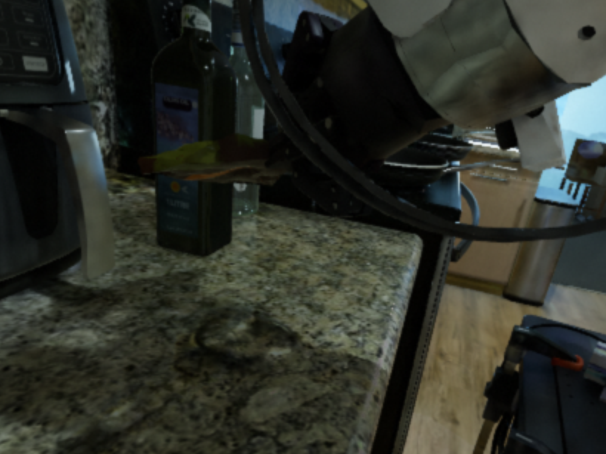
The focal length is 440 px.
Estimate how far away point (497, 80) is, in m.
0.161
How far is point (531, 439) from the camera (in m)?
0.429
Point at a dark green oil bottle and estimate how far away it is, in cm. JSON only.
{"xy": [179, 92], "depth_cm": 47.0}
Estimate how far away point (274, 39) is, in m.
1.220
